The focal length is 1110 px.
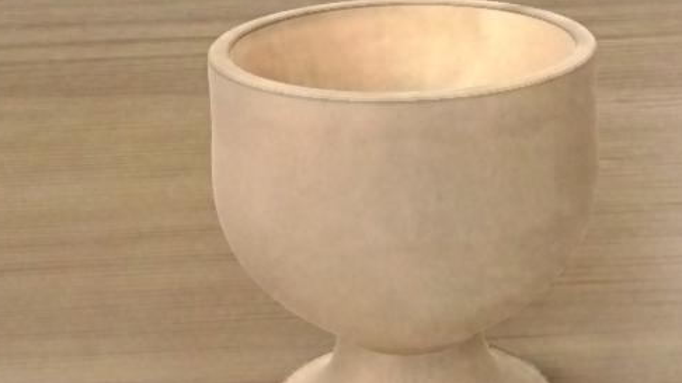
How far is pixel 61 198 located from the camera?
0.244 metres

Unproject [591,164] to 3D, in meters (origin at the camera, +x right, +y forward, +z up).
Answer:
(0.029, 0.128, 0.003)

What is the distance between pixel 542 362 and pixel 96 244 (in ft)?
0.310

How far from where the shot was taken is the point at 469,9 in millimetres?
150

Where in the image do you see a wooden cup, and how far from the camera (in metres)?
(407, 181), 0.115 metres

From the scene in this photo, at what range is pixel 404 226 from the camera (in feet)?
0.382

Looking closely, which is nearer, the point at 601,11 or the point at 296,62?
the point at 296,62

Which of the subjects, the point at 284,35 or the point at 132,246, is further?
the point at 132,246

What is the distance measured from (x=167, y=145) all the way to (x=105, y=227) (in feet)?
0.157

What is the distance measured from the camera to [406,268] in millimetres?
118

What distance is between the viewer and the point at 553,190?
0.397 feet

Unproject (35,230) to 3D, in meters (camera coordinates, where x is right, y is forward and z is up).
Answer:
(-0.061, 0.229, -0.008)

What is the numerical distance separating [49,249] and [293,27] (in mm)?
94

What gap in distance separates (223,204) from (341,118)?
0.076 ft

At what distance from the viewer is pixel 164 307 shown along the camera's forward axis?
0.641 feet

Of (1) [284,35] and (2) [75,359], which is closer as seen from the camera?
(1) [284,35]

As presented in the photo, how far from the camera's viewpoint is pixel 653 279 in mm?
194

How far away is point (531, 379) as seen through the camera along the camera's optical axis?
157 millimetres
